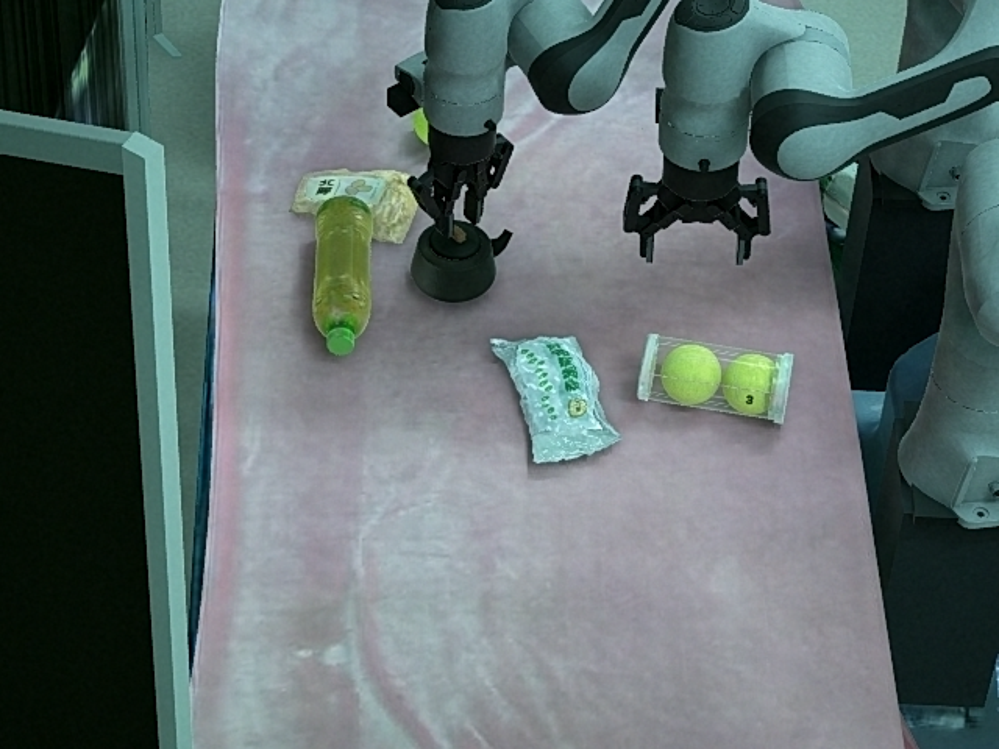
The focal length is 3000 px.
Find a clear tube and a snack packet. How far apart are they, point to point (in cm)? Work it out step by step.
Clear tube: at (706, 384), depth ≈ 326.8 cm
Snack packet: at (554, 418), depth ≈ 326.7 cm
Gap in the image plane ≈ 16.9 cm
Depth gap = 326.8 - 326.7 = 0.1 cm
Straight-line distance = √(gap in the image plane² + depth gap²) = √(16.9² + 0.1²) = 16.9 cm
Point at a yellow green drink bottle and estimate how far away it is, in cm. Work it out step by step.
Pixel: (350, 255)
Opposite edges: (315, 266), (369, 267)
Span in the image = √((369 - 315)² + (267 - 266)²) = 54 px
True span ≈ 6.1 cm
Distance = focal length · true span / span in the image = 3000 · 6.1 / 54 = 338.9 cm
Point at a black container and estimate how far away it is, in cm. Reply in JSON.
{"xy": [478, 267], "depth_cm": 339.0}
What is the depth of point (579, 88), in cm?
313.1
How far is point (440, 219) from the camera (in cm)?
335.2
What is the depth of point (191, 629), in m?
3.076
